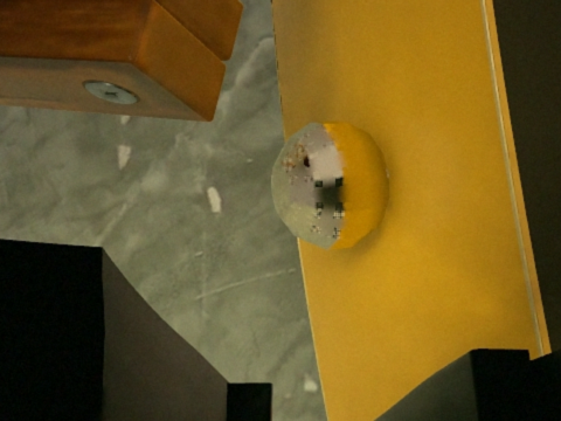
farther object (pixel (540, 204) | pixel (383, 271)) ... Pixel (383, 271).
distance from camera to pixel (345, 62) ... 14.9 cm.
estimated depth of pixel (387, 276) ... 14.2 cm.
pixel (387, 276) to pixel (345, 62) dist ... 3.8 cm.
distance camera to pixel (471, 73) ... 11.3 cm.
